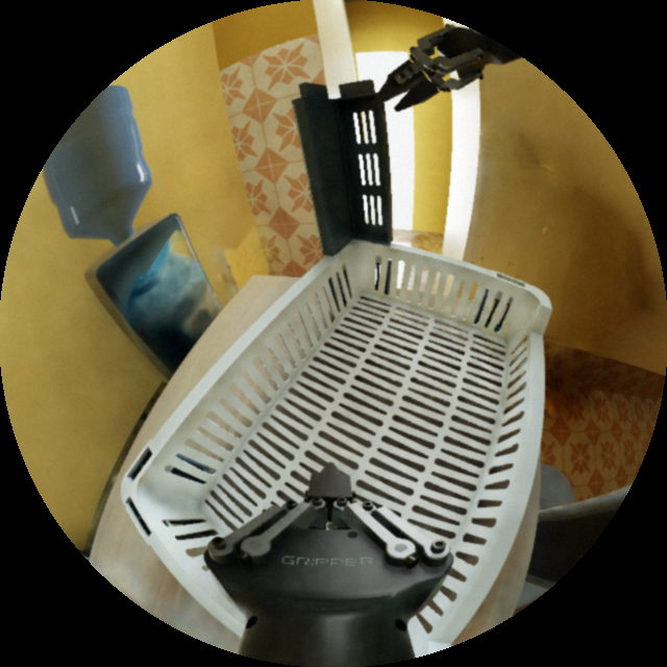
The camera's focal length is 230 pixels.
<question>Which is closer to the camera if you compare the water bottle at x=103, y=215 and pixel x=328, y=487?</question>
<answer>Pretty sure it's pixel x=328, y=487.</answer>
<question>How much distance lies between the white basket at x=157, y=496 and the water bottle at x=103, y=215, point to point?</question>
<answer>About 51.9cm apart.</answer>
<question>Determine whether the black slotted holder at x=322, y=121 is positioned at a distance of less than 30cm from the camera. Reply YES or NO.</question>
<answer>YES</answer>
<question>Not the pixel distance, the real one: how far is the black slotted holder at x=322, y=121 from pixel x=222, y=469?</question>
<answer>Close to 38.1cm.</answer>
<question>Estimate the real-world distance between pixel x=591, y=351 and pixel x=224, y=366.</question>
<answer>147.9cm or so.</answer>
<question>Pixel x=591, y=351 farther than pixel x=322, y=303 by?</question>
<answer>36.0cm more distance.</answer>
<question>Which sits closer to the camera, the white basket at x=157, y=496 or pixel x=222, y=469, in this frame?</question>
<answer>The white basket at x=157, y=496, it seems.</answer>
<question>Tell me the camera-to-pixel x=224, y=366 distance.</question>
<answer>Pixel x=224, y=366 sits about 18.5cm away.</answer>
